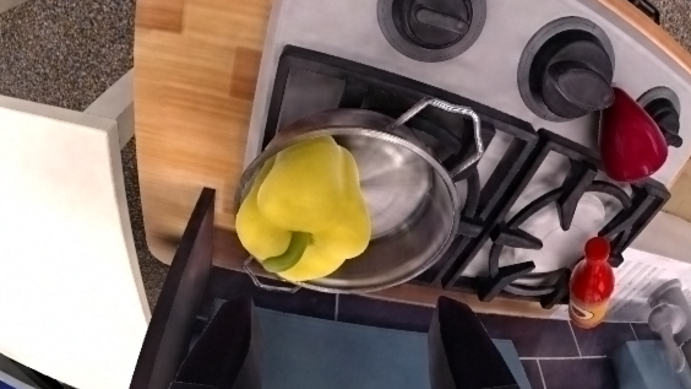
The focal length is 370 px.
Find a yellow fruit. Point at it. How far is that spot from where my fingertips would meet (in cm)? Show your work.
Where the fingertips would meet: pixel (345, 316), depth ≈ 11.3 cm
Yellow fruit: pixel (294, 227), depth ≈ 12.8 cm
Ahead = object depth - fingertip depth = 12.8 - 11.3 = 1.5 cm
Right of the fingertips ≈ -1.8 cm
Down from the fingertips ≈ -2.7 cm
Straight-line distance = √(ahead² + right² + down²) = √(1.5² + (-1.8)² + (-2.7)²) = 3.6 cm
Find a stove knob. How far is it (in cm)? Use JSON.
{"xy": [583, 75], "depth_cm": 14.2}
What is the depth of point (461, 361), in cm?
8.7
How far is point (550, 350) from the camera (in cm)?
30.7
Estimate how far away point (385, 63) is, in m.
0.165
